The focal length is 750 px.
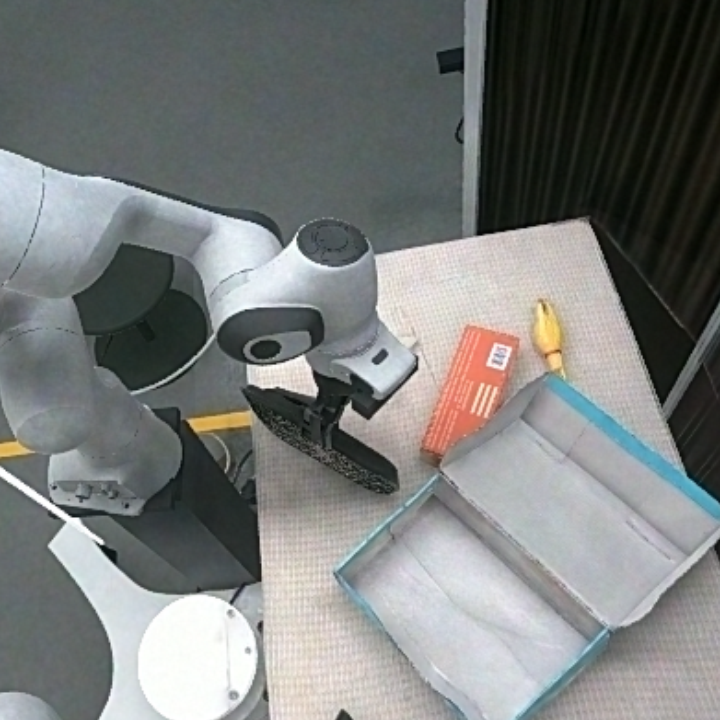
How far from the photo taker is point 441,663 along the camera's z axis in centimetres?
98.8

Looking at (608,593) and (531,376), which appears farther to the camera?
(531,376)

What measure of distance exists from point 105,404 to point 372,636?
47.4cm

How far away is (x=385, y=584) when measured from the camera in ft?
3.424

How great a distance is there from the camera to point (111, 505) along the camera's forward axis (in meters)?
1.122

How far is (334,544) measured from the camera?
3.552ft

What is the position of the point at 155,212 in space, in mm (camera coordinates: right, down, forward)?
(-203, -147, 726)

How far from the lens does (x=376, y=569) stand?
1.055m

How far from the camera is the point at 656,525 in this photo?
1.049 metres

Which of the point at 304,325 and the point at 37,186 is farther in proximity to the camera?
the point at 304,325

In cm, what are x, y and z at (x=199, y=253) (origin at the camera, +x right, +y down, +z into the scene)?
(-17.4, -11.6, 79.6)

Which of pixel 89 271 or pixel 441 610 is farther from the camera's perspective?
pixel 441 610

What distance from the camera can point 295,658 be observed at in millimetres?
1010

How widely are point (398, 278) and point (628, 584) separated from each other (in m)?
0.594

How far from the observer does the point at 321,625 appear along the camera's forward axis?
102.9 cm

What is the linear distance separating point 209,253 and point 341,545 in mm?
500

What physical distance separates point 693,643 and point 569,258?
0.602 m
